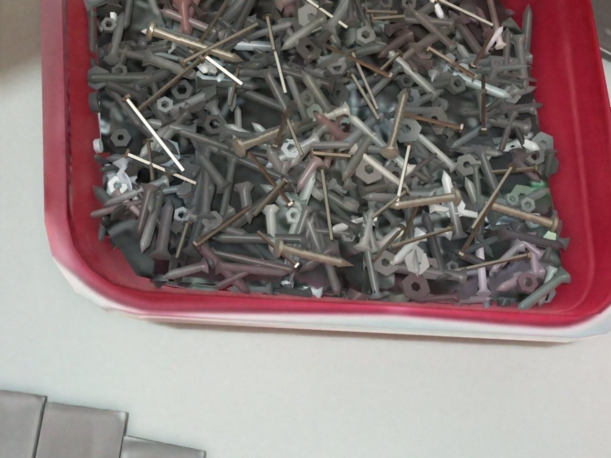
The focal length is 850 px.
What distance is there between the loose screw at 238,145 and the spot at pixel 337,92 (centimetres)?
Around 4.8 cm
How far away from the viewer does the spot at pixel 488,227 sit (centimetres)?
Around 32.1 cm
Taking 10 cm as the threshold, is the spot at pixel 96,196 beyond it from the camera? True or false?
True
